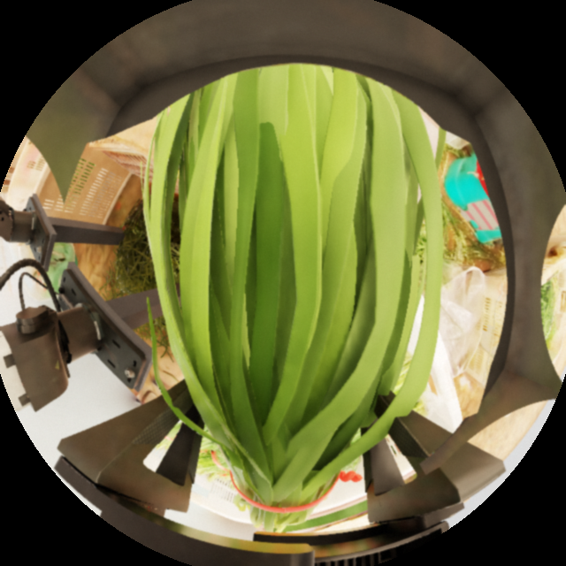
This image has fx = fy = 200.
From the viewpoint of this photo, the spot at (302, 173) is 0.048m away.
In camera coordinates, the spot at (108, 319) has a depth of 0.192m.
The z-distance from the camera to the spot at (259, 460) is 0.061m.
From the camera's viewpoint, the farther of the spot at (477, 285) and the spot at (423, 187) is the spot at (477, 285).
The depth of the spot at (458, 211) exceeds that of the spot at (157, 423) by 0.481m.
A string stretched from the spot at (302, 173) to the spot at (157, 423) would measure 0.088m.
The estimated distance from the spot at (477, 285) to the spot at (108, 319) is 0.854m.
